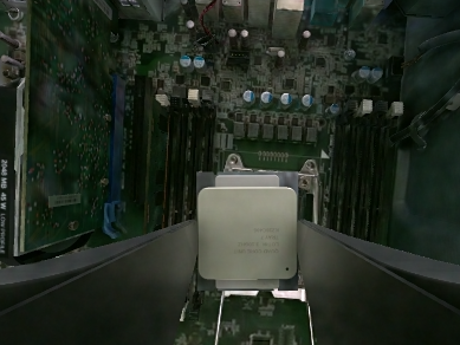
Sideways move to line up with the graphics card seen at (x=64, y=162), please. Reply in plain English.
3.8 inches left, roughly.

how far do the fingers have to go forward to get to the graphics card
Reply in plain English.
That'd be 1.3 inches.

